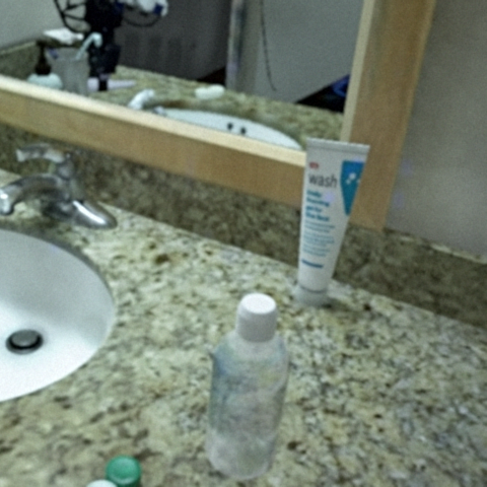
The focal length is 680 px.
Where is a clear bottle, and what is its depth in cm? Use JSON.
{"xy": [244, 407], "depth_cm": 51.6}
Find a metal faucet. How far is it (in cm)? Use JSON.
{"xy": [48, 190], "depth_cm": 87.6}
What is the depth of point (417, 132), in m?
0.712
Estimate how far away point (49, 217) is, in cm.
93.9
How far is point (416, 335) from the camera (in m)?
0.736
